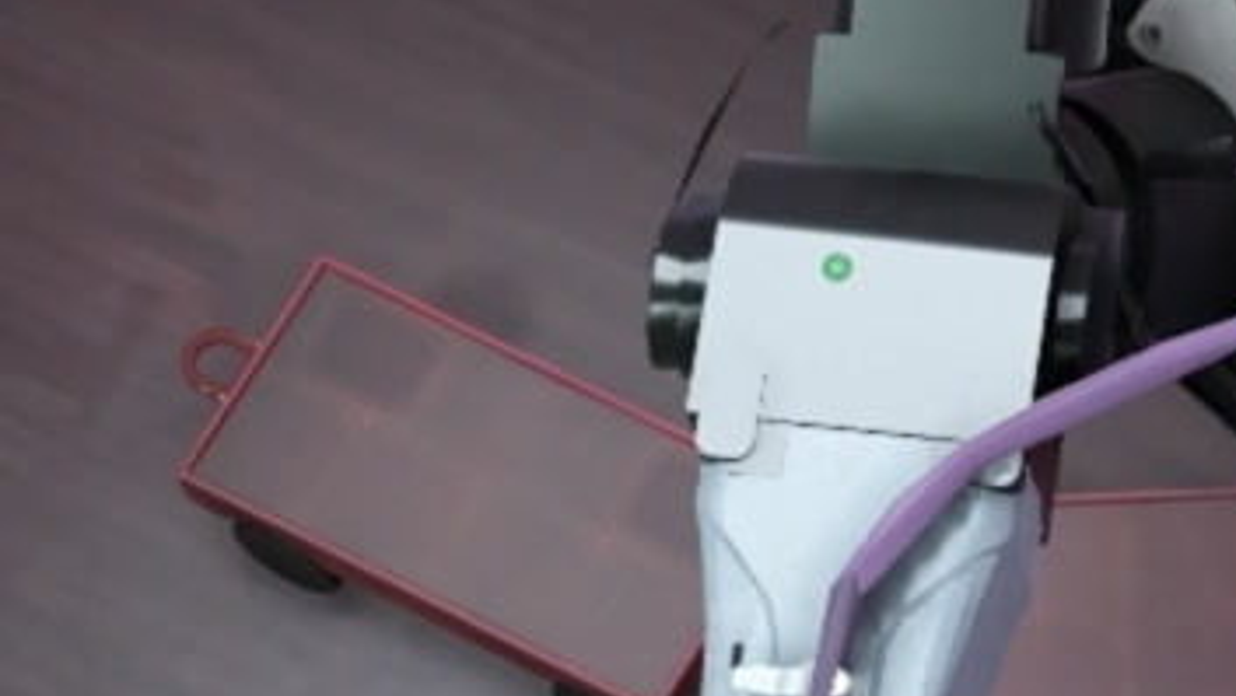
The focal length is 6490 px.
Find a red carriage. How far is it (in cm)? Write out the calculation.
Location: (341, 421)
Edge pixels: (396, 604), (524, 353)
Apparent size = sqrt((524 - 396)**2 + (604 - 353)**2) = 282 px
Real size ~ 7.6 cm
Depth = focal length * real size / apparent size = 6490 * 7.6 / 282 = 174.9 cm
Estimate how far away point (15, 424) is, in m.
1.770
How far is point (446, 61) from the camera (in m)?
1.813
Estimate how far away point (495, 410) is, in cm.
171.6
